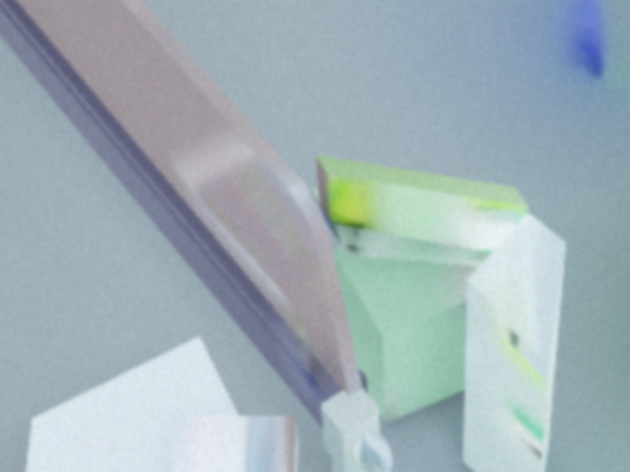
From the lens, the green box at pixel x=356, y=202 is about 5.3 feet away.
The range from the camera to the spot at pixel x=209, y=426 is 5.0 feet.
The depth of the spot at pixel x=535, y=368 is 4.9 feet.
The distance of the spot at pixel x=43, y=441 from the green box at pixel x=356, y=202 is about 1.0 feet.
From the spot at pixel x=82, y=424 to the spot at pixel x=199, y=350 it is 0.3 feet.
